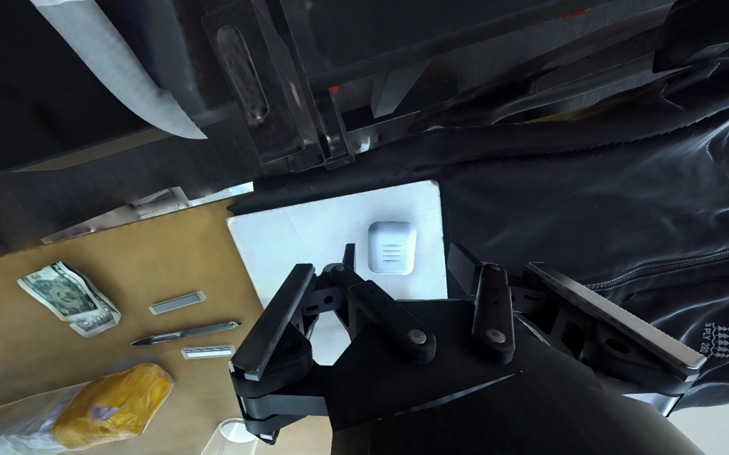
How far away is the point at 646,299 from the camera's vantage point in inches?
9.39

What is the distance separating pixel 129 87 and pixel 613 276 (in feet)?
1.245

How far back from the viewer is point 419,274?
218 mm

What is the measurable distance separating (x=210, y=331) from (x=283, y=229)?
0.174m

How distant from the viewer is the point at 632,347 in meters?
0.068

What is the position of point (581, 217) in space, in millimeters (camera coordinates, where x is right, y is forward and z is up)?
(206, 201, 10)

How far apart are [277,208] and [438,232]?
6.04 inches

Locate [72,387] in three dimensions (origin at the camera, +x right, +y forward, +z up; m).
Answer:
(-0.368, 0.268, -0.203)

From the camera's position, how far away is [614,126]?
147 mm

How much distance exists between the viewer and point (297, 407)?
65 mm

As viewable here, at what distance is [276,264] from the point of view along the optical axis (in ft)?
0.711

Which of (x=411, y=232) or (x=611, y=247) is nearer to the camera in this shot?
(x=411, y=232)

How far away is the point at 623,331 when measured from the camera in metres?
0.073

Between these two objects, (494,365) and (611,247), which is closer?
(494,365)

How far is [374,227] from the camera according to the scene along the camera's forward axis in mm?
183

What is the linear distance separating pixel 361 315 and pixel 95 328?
36.2cm

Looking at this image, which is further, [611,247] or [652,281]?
[652,281]
